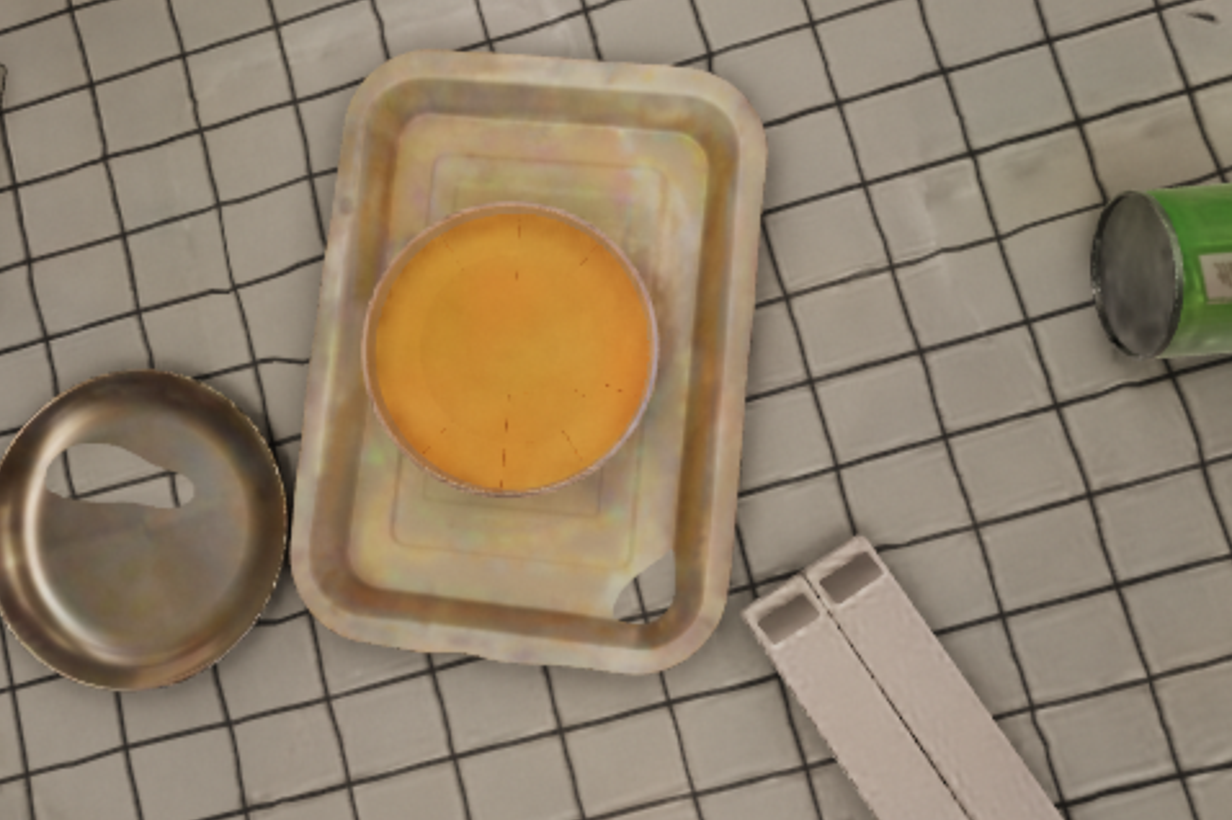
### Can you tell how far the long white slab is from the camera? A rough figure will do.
41 cm

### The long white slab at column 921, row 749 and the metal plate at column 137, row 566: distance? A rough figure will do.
34 cm

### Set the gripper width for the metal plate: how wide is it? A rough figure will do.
14 cm

